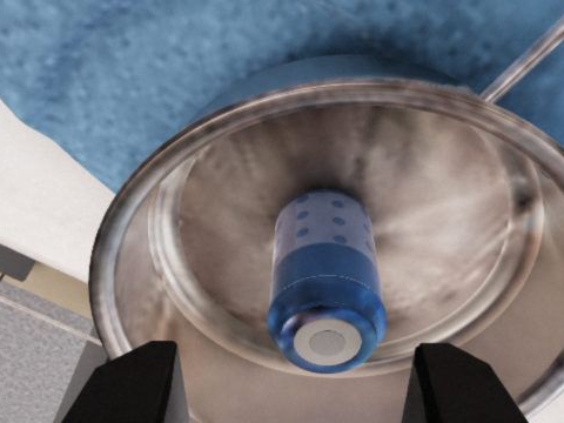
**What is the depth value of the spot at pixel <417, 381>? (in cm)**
8.6 cm

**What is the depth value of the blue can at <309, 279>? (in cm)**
10.2 cm

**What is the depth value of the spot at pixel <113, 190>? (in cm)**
14.0 cm

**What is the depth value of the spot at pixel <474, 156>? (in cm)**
12.2 cm

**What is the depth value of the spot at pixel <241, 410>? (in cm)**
14.1 cm

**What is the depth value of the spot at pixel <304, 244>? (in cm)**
11.1 cm

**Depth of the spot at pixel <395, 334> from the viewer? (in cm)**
15.2 cm

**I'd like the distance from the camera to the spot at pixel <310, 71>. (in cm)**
10.2 cm

